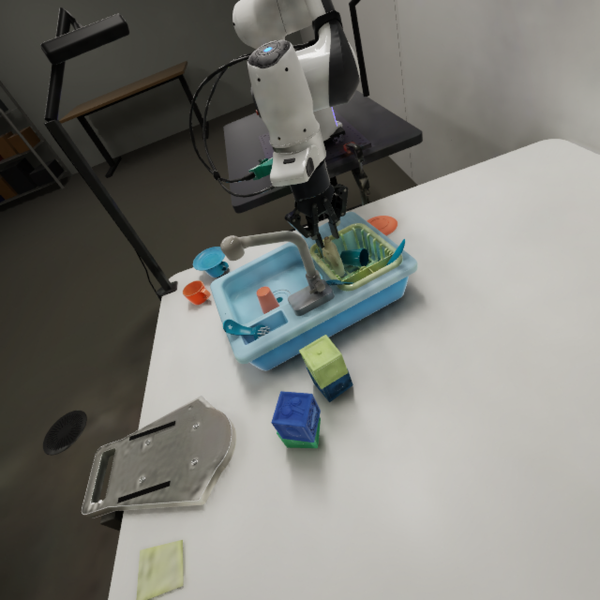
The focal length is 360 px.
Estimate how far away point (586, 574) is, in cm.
39.9
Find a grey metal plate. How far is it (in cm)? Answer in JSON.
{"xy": [182, 461], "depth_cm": 62.3}
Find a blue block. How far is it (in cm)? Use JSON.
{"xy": [298, 411], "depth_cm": 53.4}
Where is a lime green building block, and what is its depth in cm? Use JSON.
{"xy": [322, 352], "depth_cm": 59.4}
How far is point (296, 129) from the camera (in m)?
0.57
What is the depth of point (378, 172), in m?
2.54
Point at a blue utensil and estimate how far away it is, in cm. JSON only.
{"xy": [237, 330], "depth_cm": 69.4}
